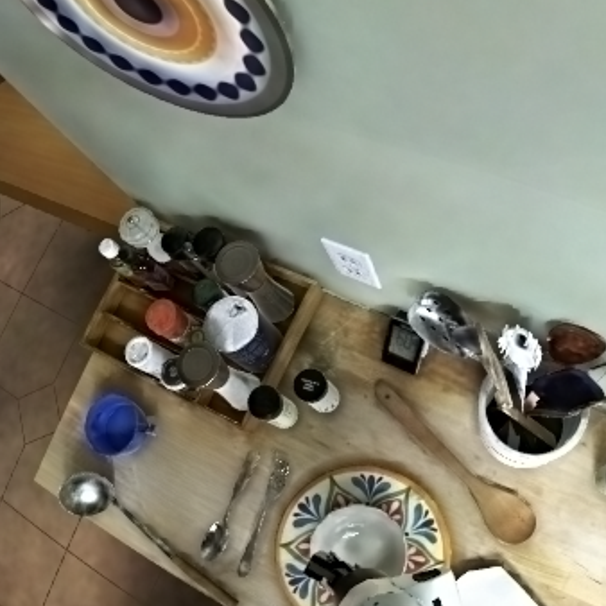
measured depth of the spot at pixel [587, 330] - 0.63 metres
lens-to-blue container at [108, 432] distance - 1.07 metres
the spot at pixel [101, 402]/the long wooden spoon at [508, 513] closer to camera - the long wooden spoon at [508, 513]
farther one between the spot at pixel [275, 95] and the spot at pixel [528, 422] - the spot at pixel [528, 422]
